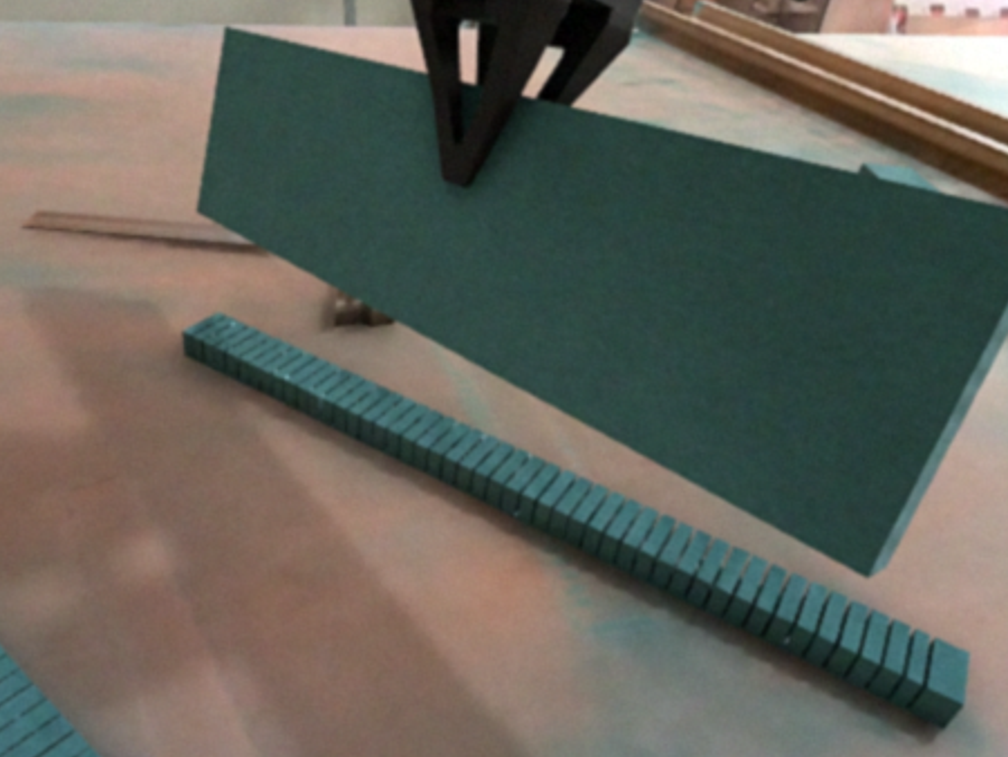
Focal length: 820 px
The estimate for the length of the teal grooved strip at [619, 543] is 39 cm.
The breadth of the teal grooved strip at [619, 543] is about 3 cm.
The depth of the teal panel at [888, 330] is 22 cm.
Between the long brown wooden rail at [785, 61] and the teal grooved strip at [619, 543], the nearer to the camera turns out to be the teal grooved strip.
